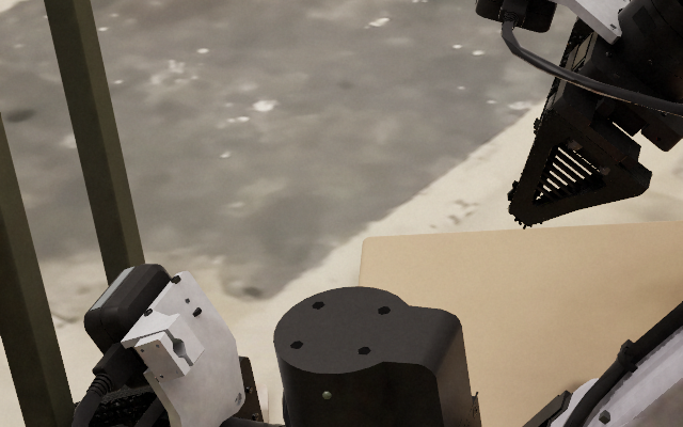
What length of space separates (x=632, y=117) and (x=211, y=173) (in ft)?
1.572

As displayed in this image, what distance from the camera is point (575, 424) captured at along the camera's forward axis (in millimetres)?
670

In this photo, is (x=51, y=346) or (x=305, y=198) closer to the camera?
(x=51, y=346)

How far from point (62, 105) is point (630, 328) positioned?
22.32 inches

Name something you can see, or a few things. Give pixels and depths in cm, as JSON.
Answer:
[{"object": "dark green metal stand", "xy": [107, 192], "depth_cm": 96.7}]

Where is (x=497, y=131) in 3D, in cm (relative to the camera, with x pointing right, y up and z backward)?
(11.8, 6.2, -133.0)

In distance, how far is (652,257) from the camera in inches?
44.62

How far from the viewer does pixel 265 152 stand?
134.3 cm

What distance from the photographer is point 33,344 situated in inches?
30.39

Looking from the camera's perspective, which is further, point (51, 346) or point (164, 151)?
point (164, 151)

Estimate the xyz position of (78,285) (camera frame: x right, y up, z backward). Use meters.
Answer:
(-0.182, -0.050, -1.222)

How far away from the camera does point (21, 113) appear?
4.709ft

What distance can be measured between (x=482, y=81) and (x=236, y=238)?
267 millimetres

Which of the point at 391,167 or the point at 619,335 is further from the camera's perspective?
the point at 391,167

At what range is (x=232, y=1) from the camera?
1.564 metres

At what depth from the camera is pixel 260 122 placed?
1.381m

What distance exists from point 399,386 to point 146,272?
0.447 ft

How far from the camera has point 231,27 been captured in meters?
1.523
